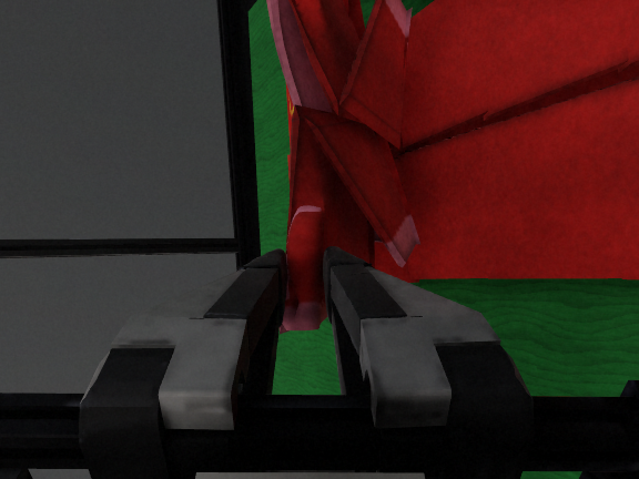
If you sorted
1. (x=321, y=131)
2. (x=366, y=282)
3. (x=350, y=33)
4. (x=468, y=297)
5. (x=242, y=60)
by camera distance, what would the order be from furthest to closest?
(x=242, y=60), (x=468, y=297), (x=350, y=33), (x=321, y=131), (x=366, y=282)

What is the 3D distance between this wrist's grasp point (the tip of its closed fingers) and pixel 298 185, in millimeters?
29

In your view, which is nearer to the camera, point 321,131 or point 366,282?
point 366,282

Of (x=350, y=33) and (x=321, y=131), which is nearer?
(x=321, y=131)

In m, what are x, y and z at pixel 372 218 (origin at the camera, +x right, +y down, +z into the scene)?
(0.023, -0.009, 0.204)

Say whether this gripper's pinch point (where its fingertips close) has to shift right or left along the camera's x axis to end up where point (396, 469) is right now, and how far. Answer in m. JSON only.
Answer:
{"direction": "right", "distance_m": 0.019}

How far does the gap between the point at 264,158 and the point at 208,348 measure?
41.9 cm

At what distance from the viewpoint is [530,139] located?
0.753 ft

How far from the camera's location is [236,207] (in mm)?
682

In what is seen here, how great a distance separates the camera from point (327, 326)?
39.4 cm

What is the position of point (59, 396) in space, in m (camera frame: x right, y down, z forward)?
(-0.051, 0.030, 0.090)

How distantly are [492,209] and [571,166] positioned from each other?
4.5cm

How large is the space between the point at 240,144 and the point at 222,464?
65.1 centimetres

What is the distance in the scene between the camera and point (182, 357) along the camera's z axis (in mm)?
85

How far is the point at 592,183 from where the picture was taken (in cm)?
20.6

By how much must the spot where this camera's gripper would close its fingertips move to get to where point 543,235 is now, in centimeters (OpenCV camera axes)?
(11.2, -0.8, 5.5)

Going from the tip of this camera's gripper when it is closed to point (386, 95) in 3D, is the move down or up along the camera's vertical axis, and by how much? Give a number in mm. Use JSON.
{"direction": "up", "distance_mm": 74}

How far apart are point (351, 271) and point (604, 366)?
0.148 meters

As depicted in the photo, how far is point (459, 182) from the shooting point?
0.266 meters

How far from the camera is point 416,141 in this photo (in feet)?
0.964

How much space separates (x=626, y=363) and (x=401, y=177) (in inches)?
6.26

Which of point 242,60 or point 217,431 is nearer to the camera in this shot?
point 217,431

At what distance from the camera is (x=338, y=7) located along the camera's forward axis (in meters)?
0.237

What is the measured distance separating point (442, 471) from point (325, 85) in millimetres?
152

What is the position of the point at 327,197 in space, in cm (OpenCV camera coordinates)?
(0.3, -1.7, 18.9)

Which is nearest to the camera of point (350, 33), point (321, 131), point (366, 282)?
point (366, 282)

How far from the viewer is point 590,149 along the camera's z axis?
0.206m
